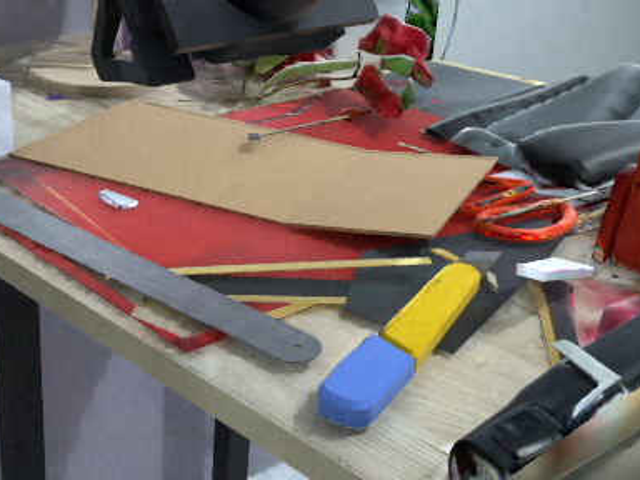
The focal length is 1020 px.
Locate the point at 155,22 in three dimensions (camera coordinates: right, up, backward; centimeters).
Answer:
(-6.3, 8.4, -39.2)

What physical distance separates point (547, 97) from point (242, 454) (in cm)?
72.0

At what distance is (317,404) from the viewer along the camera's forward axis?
47.7cm

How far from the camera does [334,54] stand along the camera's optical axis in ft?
3.328

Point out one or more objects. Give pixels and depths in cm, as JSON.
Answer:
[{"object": "steel ruler", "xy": [197, 300], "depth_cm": 55.9}, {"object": "folded black wrap", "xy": [567, 144], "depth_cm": 79.6}, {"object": "yellow blue utility knife", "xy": [442, 304], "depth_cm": 55.0}]

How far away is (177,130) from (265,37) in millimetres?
426

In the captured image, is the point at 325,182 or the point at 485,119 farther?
the point at 485,119

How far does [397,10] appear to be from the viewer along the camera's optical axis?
1056 mm

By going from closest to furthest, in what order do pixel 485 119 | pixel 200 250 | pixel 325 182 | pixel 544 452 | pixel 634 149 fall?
pixel 544 452 → pixel 200 250 → pixel 325 182 → pixel 634 149 → pixel 485 119

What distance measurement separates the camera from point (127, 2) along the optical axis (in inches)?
15.46

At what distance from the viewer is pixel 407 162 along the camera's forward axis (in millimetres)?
770

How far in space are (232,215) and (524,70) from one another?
177.6 centimetres

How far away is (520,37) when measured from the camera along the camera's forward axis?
2278 mm

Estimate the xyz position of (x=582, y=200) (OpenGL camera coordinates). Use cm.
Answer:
(19.1, 2.9, -74.2)

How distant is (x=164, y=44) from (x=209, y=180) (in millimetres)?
324

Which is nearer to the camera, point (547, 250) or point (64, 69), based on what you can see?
point (547, 250)

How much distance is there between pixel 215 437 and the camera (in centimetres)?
143.5

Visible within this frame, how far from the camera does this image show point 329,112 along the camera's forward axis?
89.8 cm
